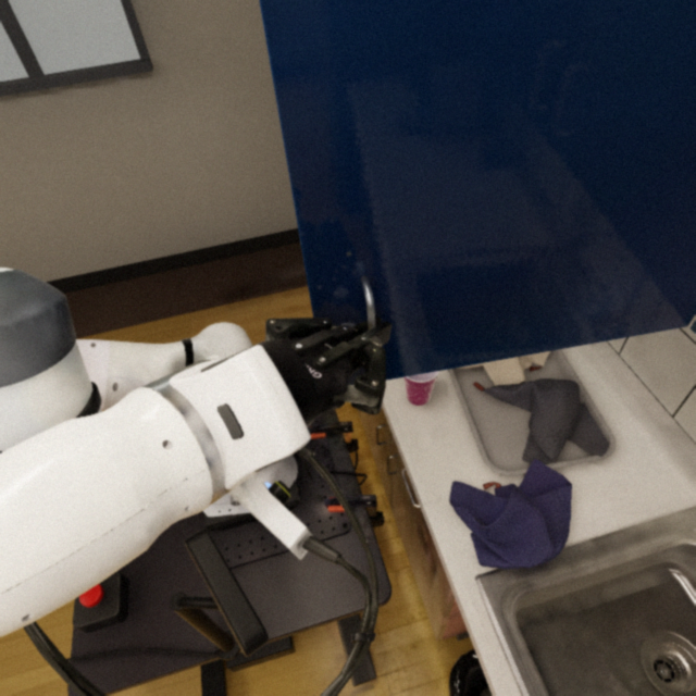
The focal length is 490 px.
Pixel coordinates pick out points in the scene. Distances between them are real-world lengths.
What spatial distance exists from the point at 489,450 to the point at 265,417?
0.948 m

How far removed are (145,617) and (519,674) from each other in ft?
2.326

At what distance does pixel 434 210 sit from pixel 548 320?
0.686 feet

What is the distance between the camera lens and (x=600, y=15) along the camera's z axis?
1.038 feet

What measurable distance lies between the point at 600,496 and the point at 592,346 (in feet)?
1.425

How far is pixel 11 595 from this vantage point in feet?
0.717

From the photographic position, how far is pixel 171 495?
27.3cm

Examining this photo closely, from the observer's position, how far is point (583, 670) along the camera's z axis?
3.090 feet

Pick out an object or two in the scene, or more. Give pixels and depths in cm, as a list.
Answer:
- dark gray towel (570, 419): 111.2 cm
- gray tray (487, 419): 117.8 cm
- purple blue towel (530, 541): 94.5 cm

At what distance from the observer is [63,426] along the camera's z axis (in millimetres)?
266

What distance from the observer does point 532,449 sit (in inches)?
43.61

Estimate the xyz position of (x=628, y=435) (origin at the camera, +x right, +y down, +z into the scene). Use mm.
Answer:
(640, 200, 1126)

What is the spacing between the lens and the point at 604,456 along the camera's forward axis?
1.075 meters

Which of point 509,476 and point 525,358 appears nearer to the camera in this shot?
point 509,476

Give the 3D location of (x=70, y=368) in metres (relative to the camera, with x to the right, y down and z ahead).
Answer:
(-0.175, 0.013, 0.311)

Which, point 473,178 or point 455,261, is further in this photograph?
point 455,261

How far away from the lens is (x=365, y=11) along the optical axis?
293mm

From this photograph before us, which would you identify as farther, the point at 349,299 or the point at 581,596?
the point at 581,596
